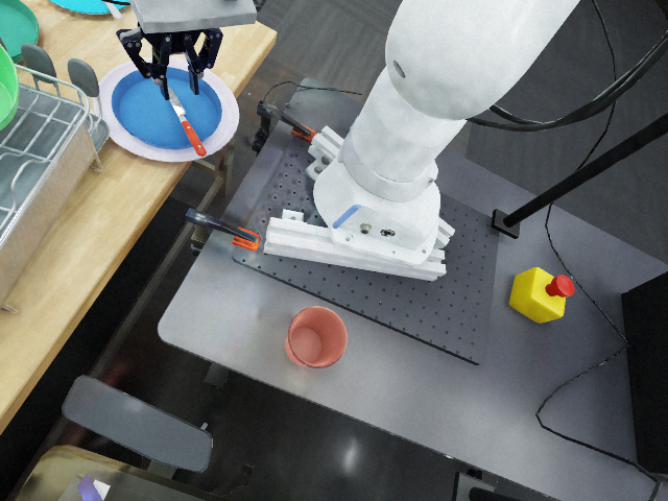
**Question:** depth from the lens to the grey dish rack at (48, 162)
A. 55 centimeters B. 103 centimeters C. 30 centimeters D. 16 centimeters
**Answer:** A

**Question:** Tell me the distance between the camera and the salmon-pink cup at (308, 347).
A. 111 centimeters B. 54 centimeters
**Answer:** B

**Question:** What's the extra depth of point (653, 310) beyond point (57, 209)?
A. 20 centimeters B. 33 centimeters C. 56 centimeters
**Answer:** A

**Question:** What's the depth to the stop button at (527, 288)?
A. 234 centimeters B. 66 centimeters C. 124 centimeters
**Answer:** B

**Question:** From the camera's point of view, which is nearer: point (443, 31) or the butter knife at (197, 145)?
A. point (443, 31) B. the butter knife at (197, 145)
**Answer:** A

